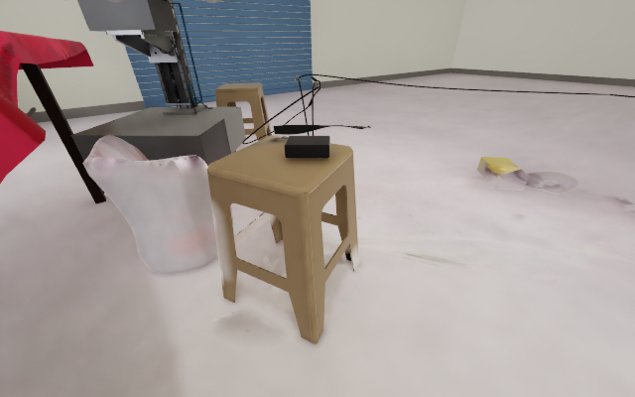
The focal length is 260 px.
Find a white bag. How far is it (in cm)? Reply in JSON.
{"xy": [150, 208], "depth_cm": 79.4}
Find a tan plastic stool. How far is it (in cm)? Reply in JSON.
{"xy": [287, 198], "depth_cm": 54.4}
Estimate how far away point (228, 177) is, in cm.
59.8
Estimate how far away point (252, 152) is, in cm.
69.5
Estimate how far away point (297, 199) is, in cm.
53.3
